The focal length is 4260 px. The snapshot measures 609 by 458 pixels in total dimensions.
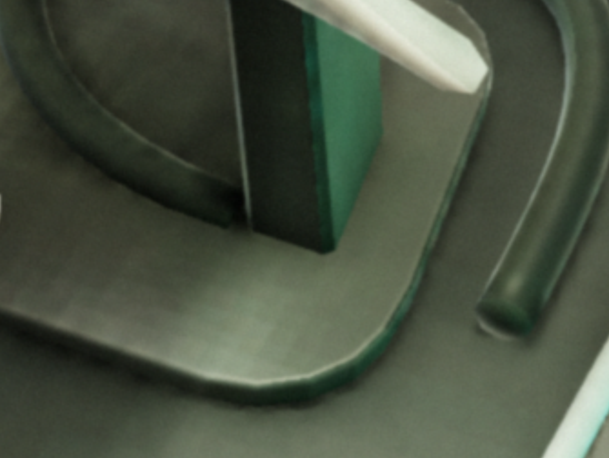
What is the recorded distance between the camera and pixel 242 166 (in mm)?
638

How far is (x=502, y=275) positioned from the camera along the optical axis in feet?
2.090

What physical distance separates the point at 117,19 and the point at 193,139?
31 millimetres

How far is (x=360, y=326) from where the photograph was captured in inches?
24.83

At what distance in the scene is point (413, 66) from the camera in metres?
0.528

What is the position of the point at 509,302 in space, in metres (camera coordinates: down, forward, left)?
(0.011, 0.633, -0.031)

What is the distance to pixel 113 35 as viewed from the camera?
2.221 feet

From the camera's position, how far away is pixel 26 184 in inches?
25.65

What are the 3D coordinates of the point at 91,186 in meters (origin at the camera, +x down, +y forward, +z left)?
(-0.007, 0.651, 0.033)

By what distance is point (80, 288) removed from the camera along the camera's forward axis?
2.084ft

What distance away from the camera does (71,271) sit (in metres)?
0.638

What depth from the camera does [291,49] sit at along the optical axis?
2.012ft

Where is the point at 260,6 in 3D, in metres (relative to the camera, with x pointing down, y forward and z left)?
(-0.032, 0.610, 0.006)

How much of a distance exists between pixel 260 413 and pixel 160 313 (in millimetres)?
22
